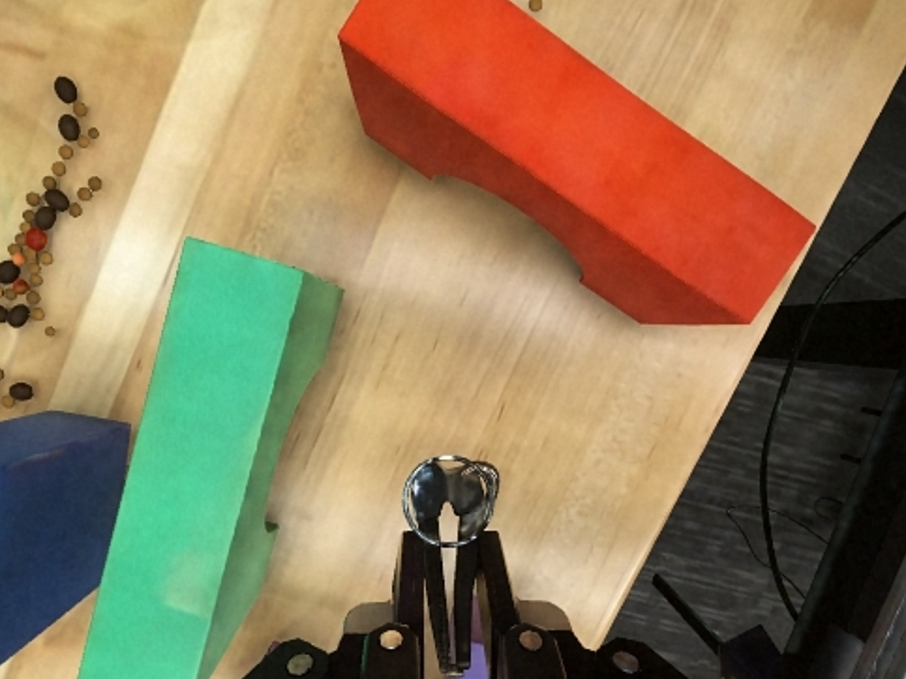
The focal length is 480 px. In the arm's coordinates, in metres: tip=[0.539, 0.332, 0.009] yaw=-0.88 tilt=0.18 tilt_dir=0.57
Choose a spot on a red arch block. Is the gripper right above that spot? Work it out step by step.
Red arch block: at (552, 107)
Where the gripper would land: (439, 477)
Error right in the picture ~ 0.029 m
Error up in the picture ~ 0.134 m
Picture right, in the arm's axes = (cos(yaw), sin(yaw)) = (cos(-0.88), sin(-0.88)) = (0.637, -0.771)
Picture up, in the arm's axes = (-sin(yaw), cos(yaw)) = (0.771, 0.637)
Move = error right * picture right + error up * picture up = 0.029 * (0.637, -0.771) + 0.134 * (0.771, 0.637) = (0.122, 0.063) m
Target = tip + move = (0.539, 0.332) + (0.122, 0.063) = (0.661, 0.395) m
Length of the move = sqrt(0.122**2 + 0.063**2) = 0.137 m
Lined up (within 0.02 m)? 0.137 >= 0.02, so no
